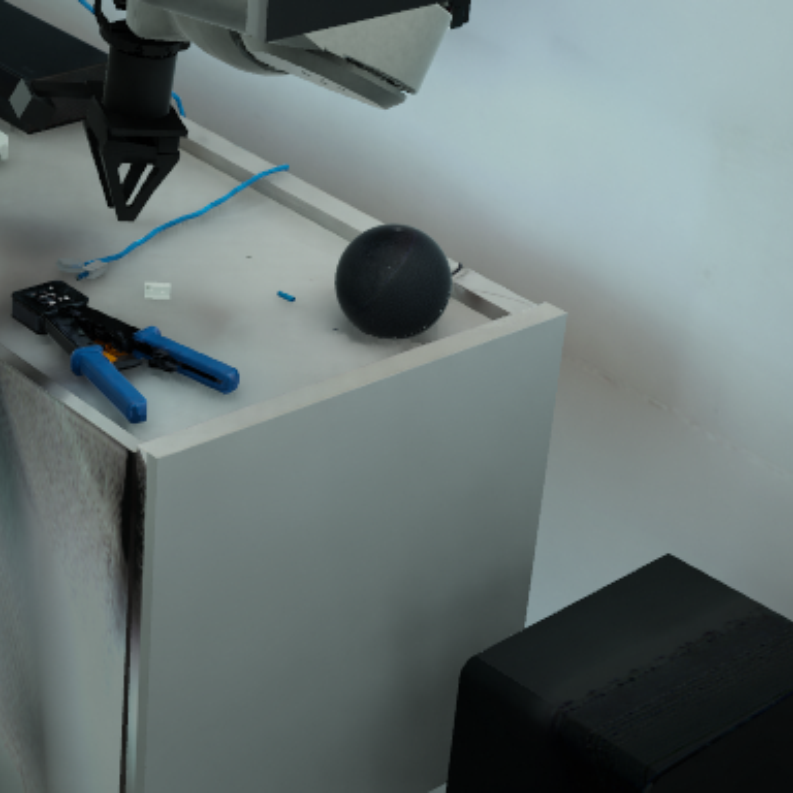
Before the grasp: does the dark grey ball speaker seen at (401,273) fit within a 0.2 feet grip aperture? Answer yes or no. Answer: no
